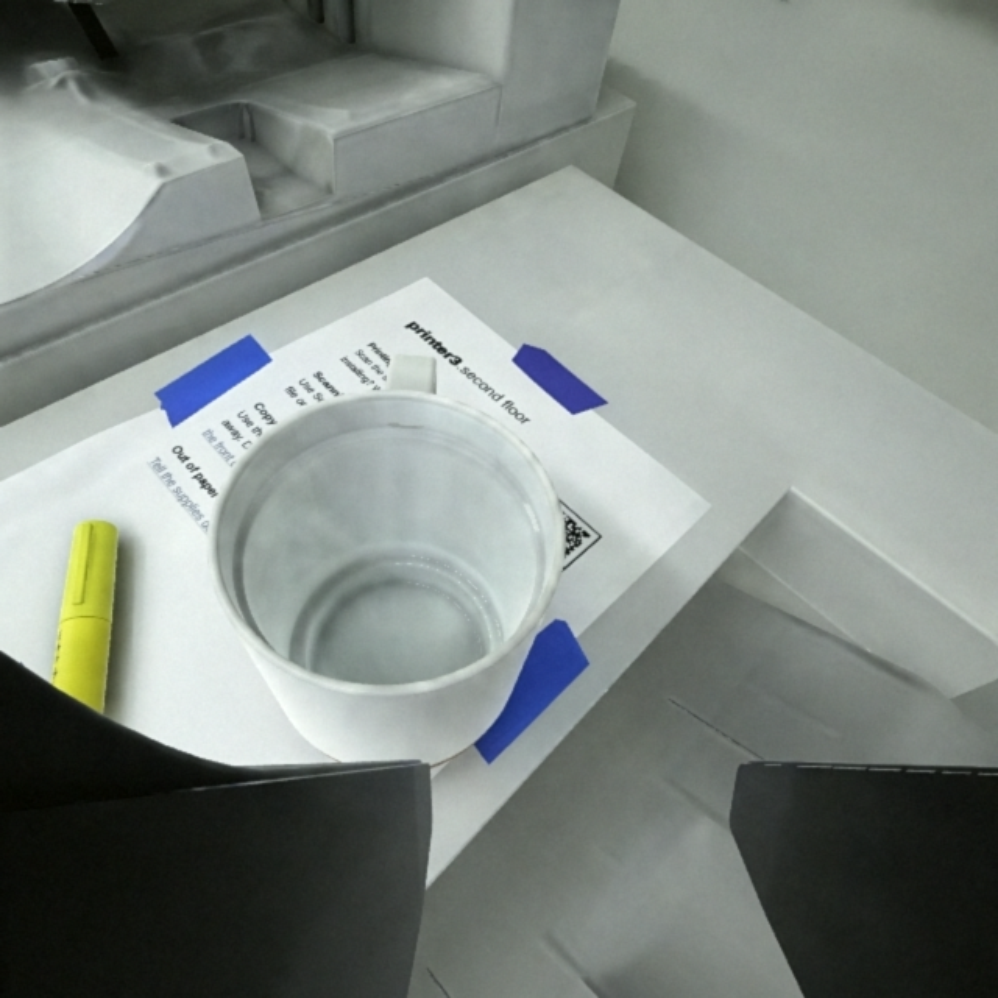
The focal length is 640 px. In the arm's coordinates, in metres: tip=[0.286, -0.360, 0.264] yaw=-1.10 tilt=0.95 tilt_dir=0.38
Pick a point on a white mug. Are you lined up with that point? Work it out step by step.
White mug: at (456, 535)
Spot straight below the gripper: (458, 882)
Offset right in the picture ≈ -0.014 m
Offset up in the picture ≈ 0.102 m
Picture right, in the arm's axes = (cos(yaw), sin(yaw)) = (cos(-1.10), sin(-1.10)) = (0.454, -0.891)
Picture up, in the arm's axes = (-sin(yaw), cos(yaw)) = (0.891, 0.454)
Move = offset right · picture right + offset up · picture up = -0.014 · (0.454, -0.891) + 0.102 · (0.891, 0.454) = (0.085, 0.059) m
Target = tip + move = (0.286, -0.360) + (0.085, 0.059) = (0.371, -0.301) m
Distance to move = √(0.085² + 0.059²) = 0.103 m
Lined up (within 0.02 m)? 0.103 ≥ 0.02, so no
